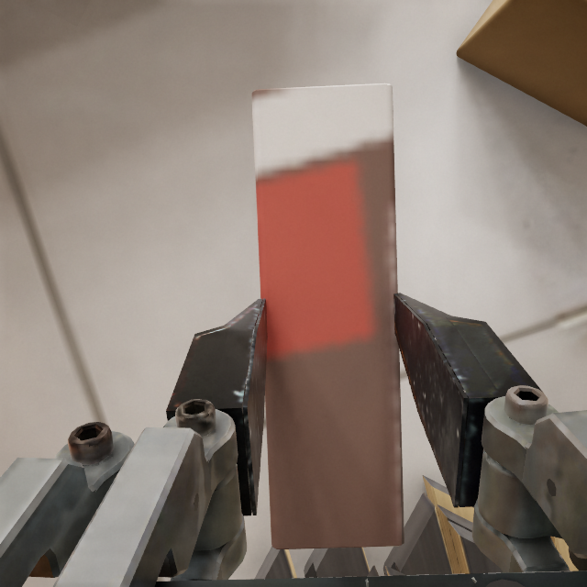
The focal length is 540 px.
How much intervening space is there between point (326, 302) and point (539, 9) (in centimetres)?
12.8

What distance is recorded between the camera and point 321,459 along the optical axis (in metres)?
0.136

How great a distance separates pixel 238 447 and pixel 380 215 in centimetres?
7.2

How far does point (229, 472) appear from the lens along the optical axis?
0.238 ft

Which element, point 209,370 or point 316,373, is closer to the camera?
point 209,370

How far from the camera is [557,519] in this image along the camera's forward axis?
60 millimetres

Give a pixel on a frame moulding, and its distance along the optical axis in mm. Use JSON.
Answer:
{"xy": [454, 519], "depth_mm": 216}

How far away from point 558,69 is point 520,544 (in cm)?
19.0

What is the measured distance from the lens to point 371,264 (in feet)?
0.433

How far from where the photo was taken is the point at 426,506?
0.700 ft

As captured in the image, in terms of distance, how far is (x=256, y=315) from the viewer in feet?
0.381

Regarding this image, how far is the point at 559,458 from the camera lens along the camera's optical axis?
2.31 inches

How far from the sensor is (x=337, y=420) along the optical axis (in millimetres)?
135

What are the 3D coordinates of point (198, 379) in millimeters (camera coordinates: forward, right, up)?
(87, -15, -14)

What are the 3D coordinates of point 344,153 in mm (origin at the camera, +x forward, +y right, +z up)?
(130, 12, 34)

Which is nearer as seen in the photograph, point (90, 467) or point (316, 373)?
point (90, 467)

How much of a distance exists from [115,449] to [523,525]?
55mm

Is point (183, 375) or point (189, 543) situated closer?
point (189, 543)
